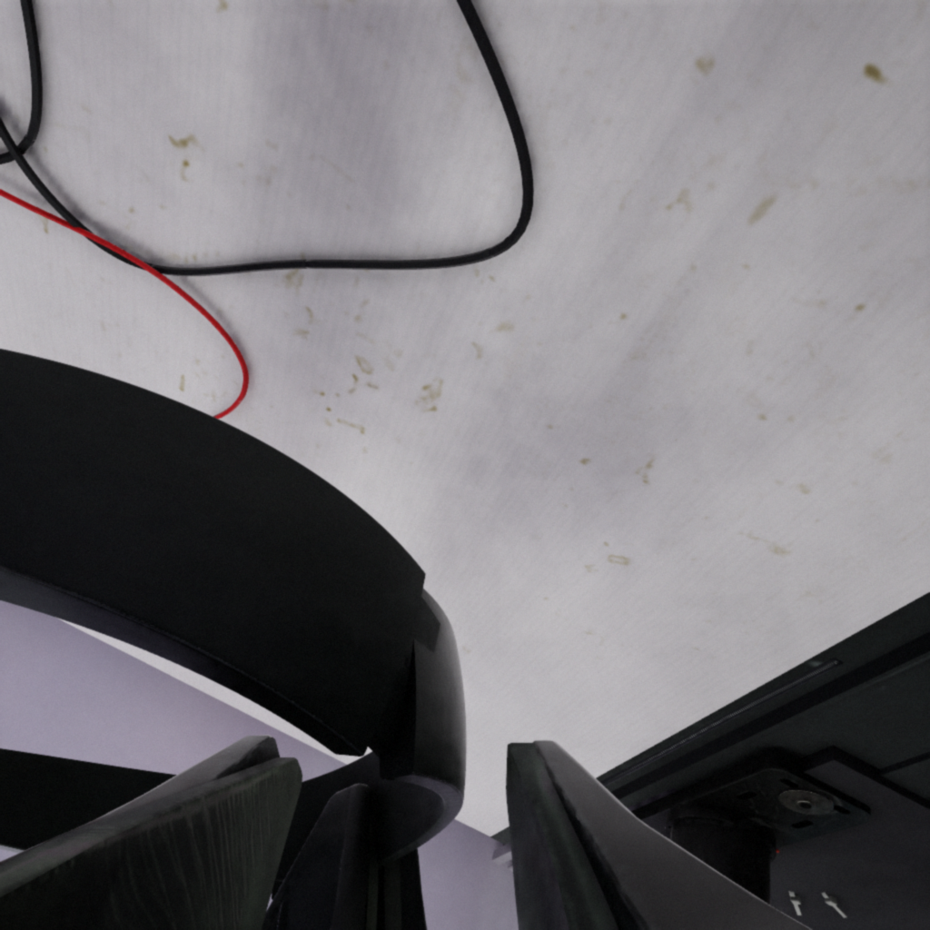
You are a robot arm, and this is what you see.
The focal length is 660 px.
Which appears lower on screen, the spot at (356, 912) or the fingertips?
the spot at (356, 912)
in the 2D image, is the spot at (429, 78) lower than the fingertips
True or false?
false
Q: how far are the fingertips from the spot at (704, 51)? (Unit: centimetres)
approx. 19.0 cm
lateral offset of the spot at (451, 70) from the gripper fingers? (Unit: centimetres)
0.7 cm right
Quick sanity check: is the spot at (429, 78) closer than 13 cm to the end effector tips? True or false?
false
